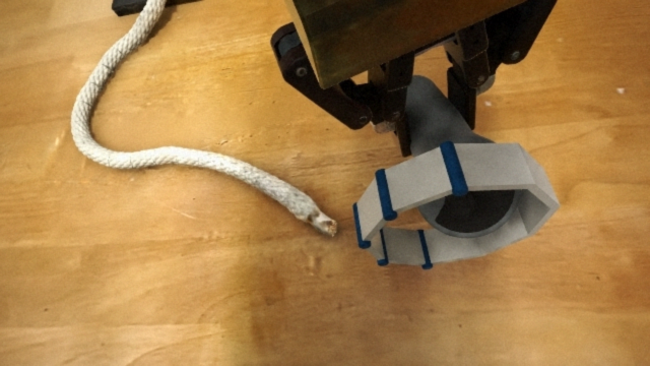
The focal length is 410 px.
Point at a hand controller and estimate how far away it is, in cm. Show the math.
Position in the image: (497, 211)
Endpoints: (398, 264), (488, 139)
Apparent span = sqrt((488 - 398)^2 + (264 - 139)^2) = 154 px
Actual span: about 7.9 cm
Distance = focal length * actual span / apparent span = 410 * 7.9 / 154 = 21.0 cm
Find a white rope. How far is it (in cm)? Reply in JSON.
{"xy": [79, 120], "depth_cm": 45.1}
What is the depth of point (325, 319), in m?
0.325
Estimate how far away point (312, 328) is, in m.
0.325
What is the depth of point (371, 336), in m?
0.313
